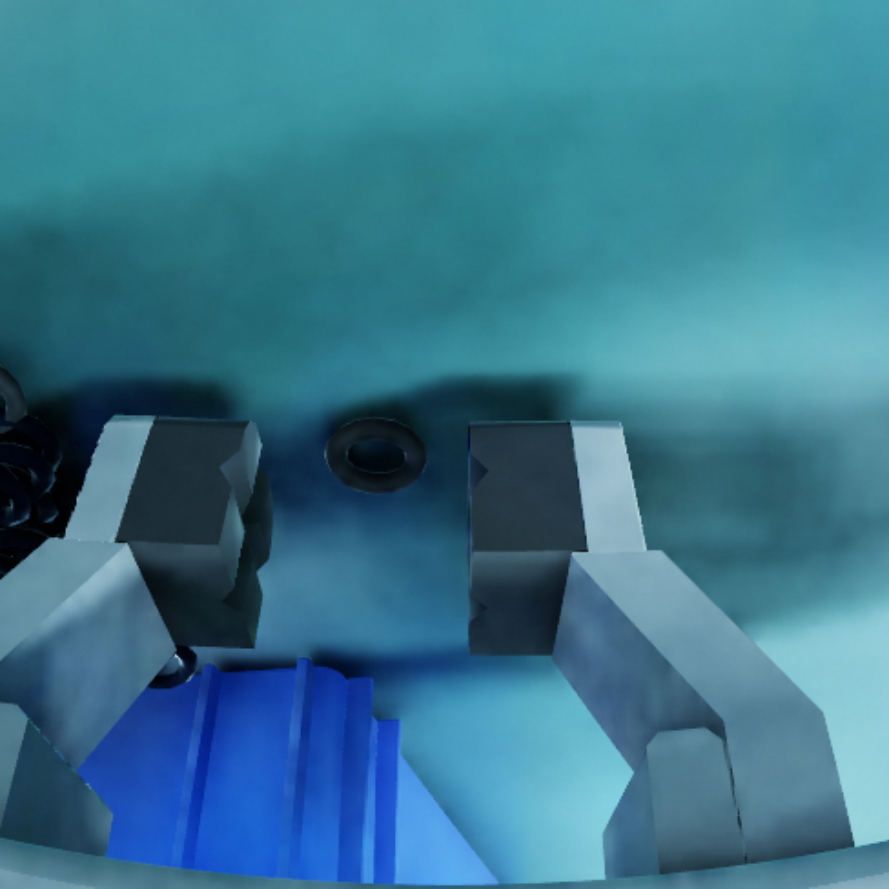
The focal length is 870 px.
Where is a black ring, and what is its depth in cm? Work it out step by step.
Position in the image: (337, 458)
Endpoints: (324, 455), (427, 455)
Apparent size = 427 - 324 = 103 px
Physical size ≈ 1.1 cm
Depth = focal length × physical size / apparent size = 870 × 1.1 / 103 = 9.3 cm
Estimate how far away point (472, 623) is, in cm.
7.7
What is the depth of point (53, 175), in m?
0.075
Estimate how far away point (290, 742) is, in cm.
11.2
